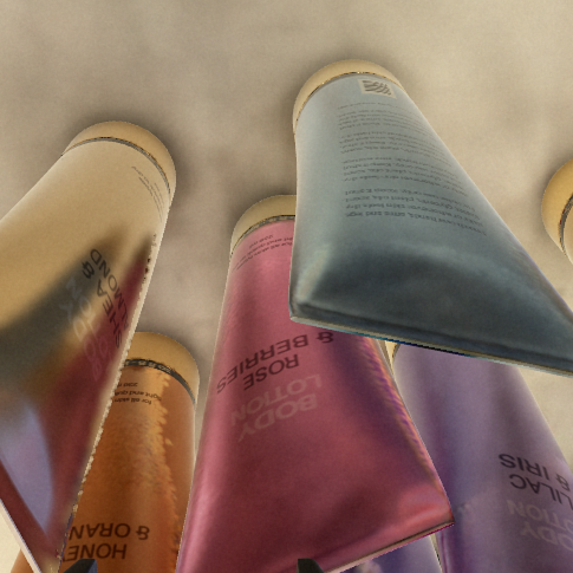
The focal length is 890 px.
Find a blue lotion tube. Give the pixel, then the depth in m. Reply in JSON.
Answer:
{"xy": [415, 214], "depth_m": 0.217}

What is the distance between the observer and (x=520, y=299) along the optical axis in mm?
199

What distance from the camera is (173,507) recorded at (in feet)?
1.003

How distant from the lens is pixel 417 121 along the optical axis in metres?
0.284

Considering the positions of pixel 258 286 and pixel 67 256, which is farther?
pixel 258 286

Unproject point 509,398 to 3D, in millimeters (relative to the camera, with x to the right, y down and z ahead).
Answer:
(77, 39, 313)

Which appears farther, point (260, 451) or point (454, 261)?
point (260, 451)

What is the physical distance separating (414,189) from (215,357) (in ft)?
0.311

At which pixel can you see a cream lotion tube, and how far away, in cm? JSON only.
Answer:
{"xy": [43, 389], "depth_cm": 20.7}

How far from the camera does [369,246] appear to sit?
20.3 cm

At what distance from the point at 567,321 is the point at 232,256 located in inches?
6.75

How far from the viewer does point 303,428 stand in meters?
0.232

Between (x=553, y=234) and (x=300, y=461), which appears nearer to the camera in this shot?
(x=300, y=461)

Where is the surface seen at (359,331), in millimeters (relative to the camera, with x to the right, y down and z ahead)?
(15, 9, 180)

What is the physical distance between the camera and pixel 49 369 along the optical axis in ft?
0.692

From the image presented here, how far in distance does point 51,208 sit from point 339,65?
140mm

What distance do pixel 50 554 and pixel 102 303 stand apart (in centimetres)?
6.8

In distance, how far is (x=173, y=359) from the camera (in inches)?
15.08

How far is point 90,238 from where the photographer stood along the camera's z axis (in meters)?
0.252
